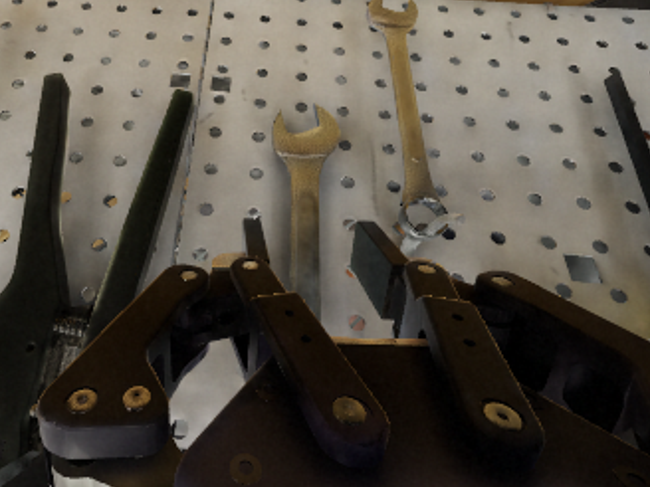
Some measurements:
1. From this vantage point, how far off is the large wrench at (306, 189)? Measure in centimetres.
Roughly 20.5 cm
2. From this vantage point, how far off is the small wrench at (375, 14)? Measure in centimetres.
Roughly 24.9 cm
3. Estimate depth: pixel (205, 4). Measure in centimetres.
Roughly 25.4 cm
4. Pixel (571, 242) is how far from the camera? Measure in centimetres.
Roughly 25.4 cm
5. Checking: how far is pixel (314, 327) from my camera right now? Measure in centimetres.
Roughly 9.1 cm
